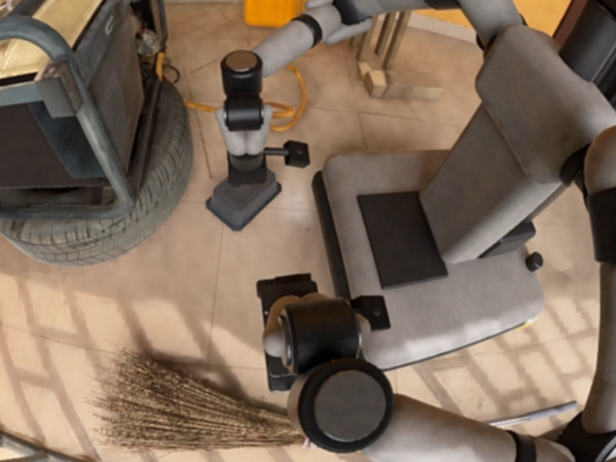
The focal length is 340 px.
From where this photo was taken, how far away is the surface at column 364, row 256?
25.0 inches.
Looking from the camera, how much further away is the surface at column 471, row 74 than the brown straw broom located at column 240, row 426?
33.2 inches.
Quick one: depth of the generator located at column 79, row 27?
13.1 inches.
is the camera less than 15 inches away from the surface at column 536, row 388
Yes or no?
No.
